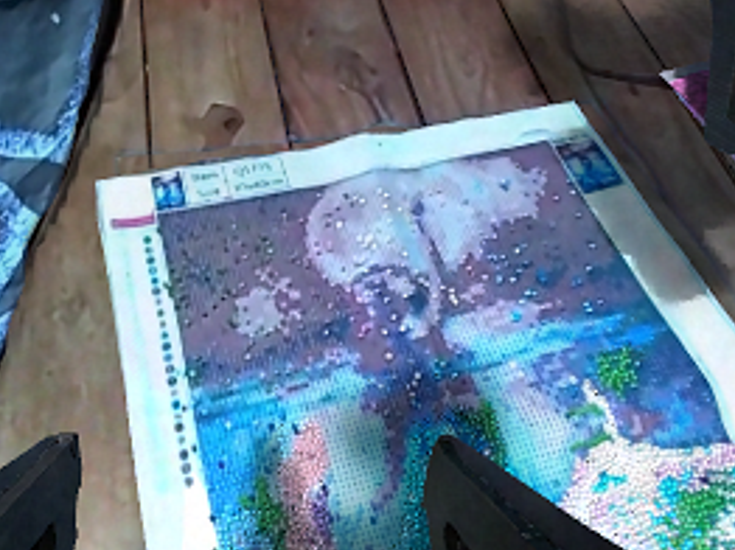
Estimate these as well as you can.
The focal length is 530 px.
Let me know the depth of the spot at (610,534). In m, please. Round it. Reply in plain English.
The camera is separated from the spot at (610,534) by 0.25 m.
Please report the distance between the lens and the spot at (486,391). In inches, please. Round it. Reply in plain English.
From where the picture was taken, the spot at (486,391) is about 11 in away.
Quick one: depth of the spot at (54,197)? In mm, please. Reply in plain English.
The spot at (54,197) appears at a camera distance of 252 mm.
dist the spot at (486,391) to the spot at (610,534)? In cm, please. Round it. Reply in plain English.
The straight-line distance between the spot at (486,391) and the spot at (610,534) is 7 cm.
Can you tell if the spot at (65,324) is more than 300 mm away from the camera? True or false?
false
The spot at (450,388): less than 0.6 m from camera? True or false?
true
